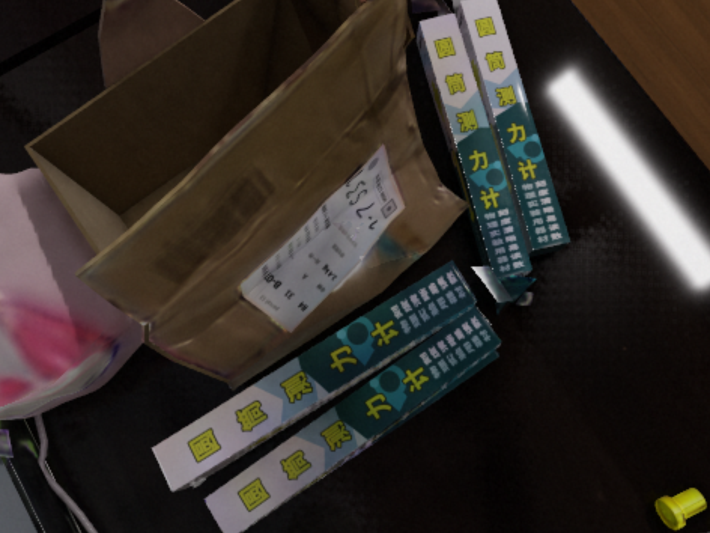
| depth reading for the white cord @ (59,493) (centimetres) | 48.4 |
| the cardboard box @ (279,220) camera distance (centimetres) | 36.6 |
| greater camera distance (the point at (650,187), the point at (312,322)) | point at (650,187) |
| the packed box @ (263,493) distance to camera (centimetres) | 42.6 |
